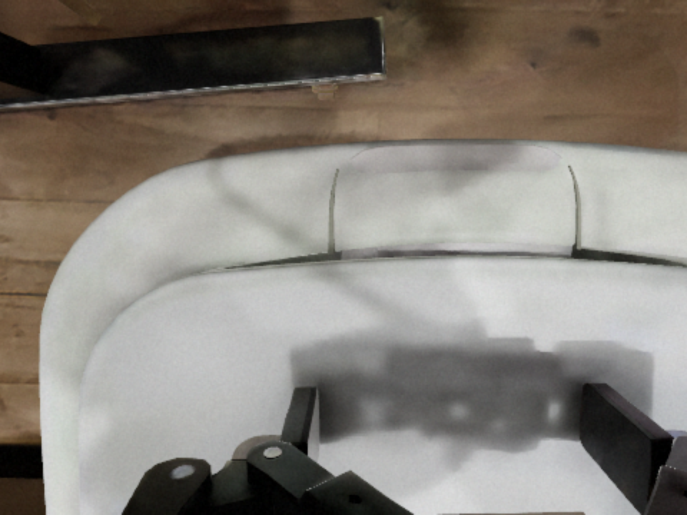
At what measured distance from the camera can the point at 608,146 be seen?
168 mm

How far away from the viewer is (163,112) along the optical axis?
726mm

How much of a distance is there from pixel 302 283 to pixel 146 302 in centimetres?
5.2

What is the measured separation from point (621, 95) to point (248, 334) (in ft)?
2.497

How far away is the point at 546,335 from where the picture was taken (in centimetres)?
15.2

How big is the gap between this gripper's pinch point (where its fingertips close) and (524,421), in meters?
0.028

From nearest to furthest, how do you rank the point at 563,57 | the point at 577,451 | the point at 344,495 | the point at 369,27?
1. the point at 344,495
2. the point at 577,451
3. the point at 369,27
4. the point at 563,57

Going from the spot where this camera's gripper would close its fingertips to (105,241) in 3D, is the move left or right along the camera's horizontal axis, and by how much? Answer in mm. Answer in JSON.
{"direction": "left", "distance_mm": 120}

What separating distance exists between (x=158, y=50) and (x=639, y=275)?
65.0cm

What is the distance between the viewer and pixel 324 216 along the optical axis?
164 millimetres

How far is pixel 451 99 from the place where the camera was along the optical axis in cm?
70.9

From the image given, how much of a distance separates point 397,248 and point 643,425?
0.089 metres

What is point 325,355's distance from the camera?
0.507ft

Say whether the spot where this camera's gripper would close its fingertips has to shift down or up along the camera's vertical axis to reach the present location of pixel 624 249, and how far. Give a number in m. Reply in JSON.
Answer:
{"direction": "up", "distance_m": 0.051}

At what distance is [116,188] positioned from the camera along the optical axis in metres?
0.745

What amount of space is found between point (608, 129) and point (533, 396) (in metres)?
0.699

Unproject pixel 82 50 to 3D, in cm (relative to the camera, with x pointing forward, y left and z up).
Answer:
(63.0, 34.3, 27.2)

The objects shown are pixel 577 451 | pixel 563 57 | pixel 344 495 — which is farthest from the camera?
pixel 563 57

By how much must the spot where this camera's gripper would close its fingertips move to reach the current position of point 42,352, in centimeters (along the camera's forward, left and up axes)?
(1.4, 14.6, 1.3)

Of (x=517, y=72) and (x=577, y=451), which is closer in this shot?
(x=577, y=451)

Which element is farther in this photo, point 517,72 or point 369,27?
point 517,72

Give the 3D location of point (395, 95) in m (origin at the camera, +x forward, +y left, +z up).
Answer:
(0.711, -0.080, 0.247)

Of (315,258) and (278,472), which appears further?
(315,258)

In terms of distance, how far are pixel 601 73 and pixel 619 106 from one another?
5.7 centimetres

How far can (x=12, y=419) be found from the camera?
2.643 ft

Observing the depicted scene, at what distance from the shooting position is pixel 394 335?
0.504 feet

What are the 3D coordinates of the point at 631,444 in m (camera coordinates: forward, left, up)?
(0.121, -0.076, -0.049)
